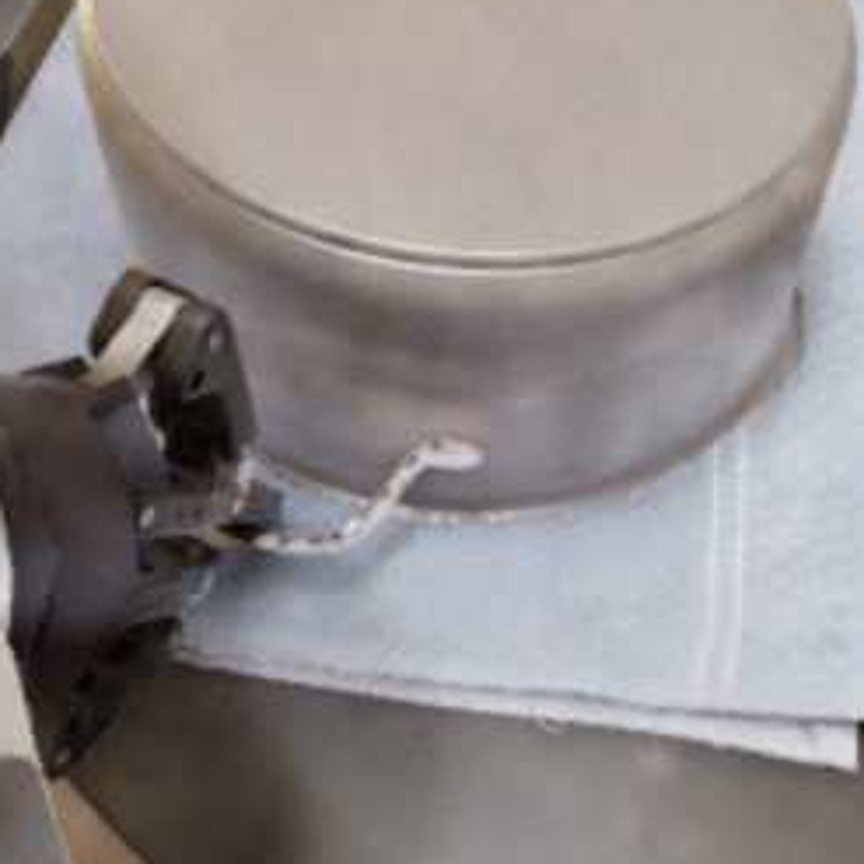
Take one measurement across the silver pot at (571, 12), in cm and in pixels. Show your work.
Physical size ~ 21.8 cm
Opposite edges: (112, 197), (856, 79)
Size in pixels = sqrt((856 - 112)**2 + (197 - 79)**2) = 753 px
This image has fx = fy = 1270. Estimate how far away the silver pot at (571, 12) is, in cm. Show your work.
Depth = focal length * physical size / size in pixels = 1270 * 21.8 / 753 = 36.8 cm
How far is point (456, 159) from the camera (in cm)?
34.4
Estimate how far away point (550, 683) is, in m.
0.39
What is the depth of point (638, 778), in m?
0.39
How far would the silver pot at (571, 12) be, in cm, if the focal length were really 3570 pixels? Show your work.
Depth = focal length * physical size / size in pixels = 3570 * 21.8 / 753 = 103.4 cm
